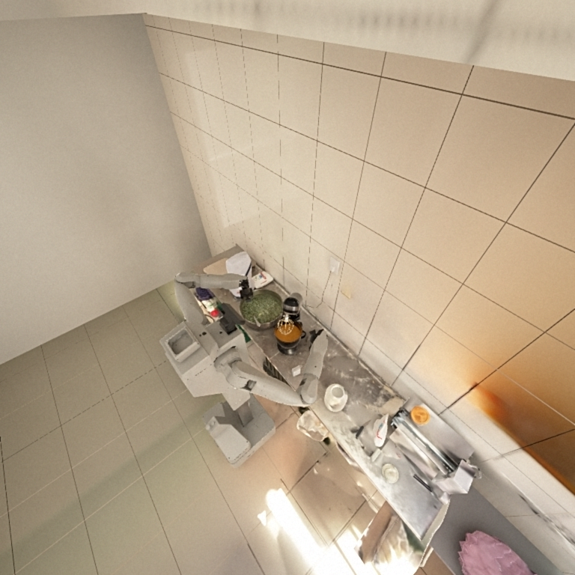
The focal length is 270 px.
distance from camera to the translucent white plastic jar located at column 337, row 402? (Unit: feet) 6.1 ft or so.
Please tell me whether point column 571, row 488 or the white sugar bag located at column 381, row 425 is farther from the camera. That would be the white sugar bag located at column 381, row 425.
distance camera point column 513, row 415
(Unit: feet) 4.4 ft or so.
